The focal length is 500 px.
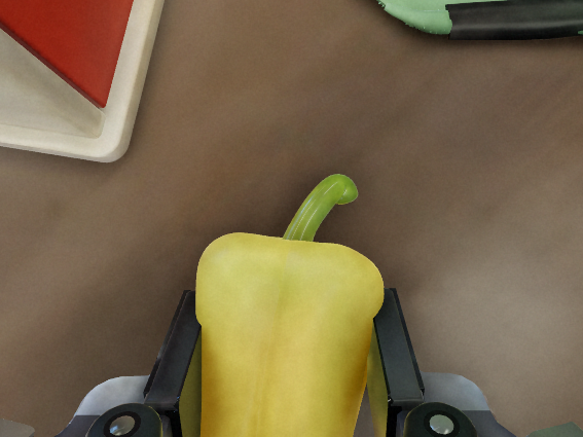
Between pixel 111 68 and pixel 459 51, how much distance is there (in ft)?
0.388

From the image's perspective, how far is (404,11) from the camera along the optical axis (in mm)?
166

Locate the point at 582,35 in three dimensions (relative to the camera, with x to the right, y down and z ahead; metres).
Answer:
(0.102, -0.064, 0.165)

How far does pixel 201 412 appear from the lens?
11.3cm

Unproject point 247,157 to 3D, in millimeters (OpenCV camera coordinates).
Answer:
(-14, -22, 168)

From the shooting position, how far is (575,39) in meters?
0.167

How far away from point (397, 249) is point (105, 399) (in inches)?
3.78

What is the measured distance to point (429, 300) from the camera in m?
0.159

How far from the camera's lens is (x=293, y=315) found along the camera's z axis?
0.107m

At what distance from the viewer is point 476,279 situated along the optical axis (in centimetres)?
15.9

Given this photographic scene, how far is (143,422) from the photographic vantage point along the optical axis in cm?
8.7

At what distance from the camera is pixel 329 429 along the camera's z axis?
0.359ft

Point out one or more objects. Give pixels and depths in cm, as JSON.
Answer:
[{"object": "yellow bell pepper", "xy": [266, 307], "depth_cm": 10.9}]

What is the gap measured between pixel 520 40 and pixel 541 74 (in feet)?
0.047
